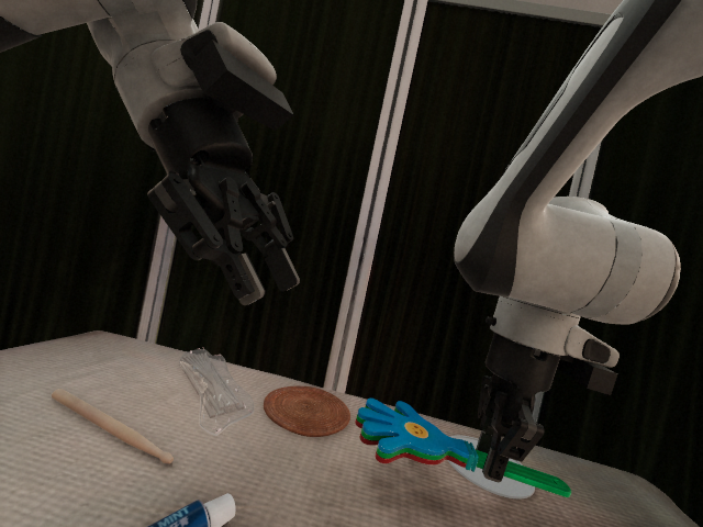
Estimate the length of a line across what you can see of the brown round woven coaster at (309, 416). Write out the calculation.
Real size ≈ 15.9 cm
Edge pixels: (263, 407), (350, 415)
Apparent size = √((350 - 263)² + (415 - 407)²) = 87 px
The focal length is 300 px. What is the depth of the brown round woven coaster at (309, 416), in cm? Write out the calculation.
Distance from the camera = focal length · real size / apparent size = 300 · 15.9 / 87 = 54.8 cm
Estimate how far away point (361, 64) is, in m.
0.797
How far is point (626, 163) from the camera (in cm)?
70.3
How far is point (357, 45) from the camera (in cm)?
80.0
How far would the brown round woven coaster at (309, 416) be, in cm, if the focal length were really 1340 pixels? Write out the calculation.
Distance from the camera = focal length · real size / apparent size = 1340 · 15.9 / 87 = 244.9 cm
